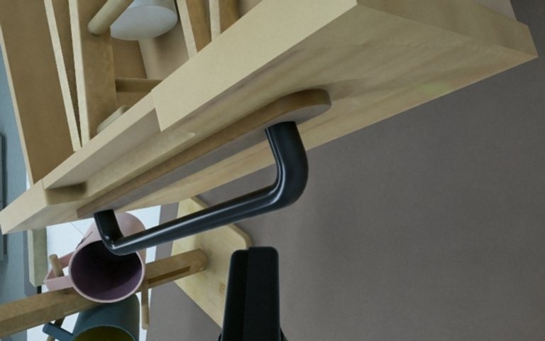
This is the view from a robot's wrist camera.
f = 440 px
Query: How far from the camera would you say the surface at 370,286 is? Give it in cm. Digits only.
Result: 47.9
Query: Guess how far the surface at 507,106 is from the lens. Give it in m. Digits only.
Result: 0.366
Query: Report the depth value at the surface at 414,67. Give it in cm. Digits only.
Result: 15.7
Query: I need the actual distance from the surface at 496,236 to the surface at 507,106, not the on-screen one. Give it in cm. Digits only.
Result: 11.2
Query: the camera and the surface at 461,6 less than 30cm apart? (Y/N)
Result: Y
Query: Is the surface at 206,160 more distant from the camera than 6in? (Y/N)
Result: Y
